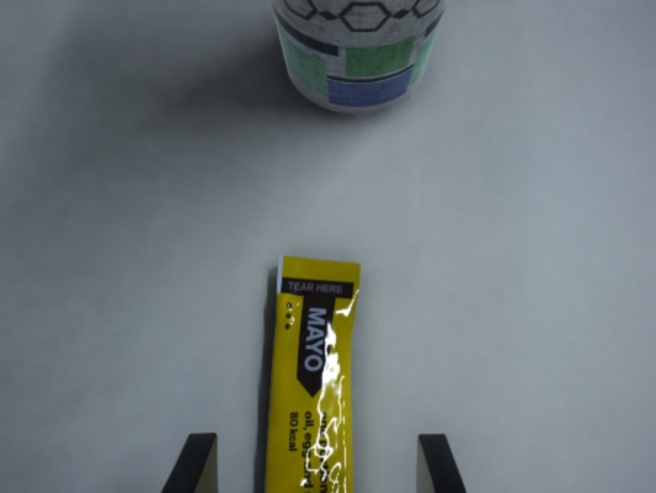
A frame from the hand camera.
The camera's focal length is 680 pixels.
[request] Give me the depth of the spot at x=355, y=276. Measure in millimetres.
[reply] ~246 mm.
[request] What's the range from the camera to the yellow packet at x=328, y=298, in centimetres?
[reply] ~24.0 cm.
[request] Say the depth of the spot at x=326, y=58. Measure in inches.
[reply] ~10.0 in.
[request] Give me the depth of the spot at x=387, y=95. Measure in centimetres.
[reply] ~27.6 cm.
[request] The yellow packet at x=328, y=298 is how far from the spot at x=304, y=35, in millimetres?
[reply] ~96 mm.
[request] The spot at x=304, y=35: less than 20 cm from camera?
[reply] No.
